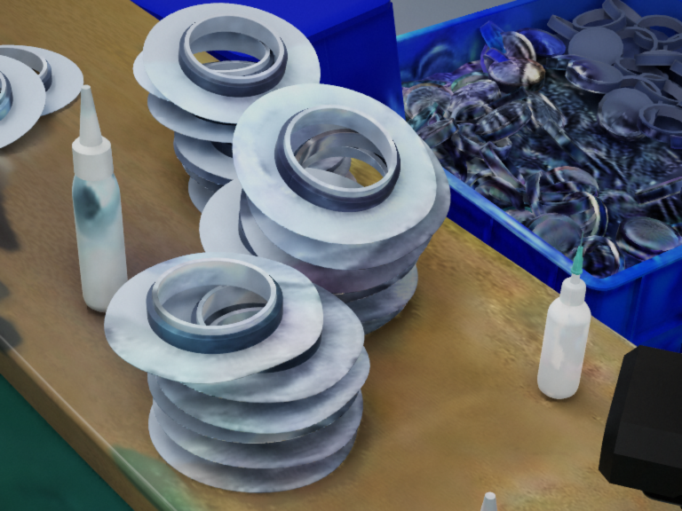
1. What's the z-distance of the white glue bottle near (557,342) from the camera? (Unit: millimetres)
879 millimetres
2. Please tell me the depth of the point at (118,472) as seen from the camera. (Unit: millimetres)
849 millimetres
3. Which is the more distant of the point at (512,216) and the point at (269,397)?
The point at (512,216)
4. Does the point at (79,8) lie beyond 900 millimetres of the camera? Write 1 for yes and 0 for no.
1
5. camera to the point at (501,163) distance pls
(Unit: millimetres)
1785 millimetres
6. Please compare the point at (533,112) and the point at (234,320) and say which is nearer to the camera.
The point at (234,320)
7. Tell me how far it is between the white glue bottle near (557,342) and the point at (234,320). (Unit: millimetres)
173 millimetres
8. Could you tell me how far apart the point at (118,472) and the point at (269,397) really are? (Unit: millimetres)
103 millimetres
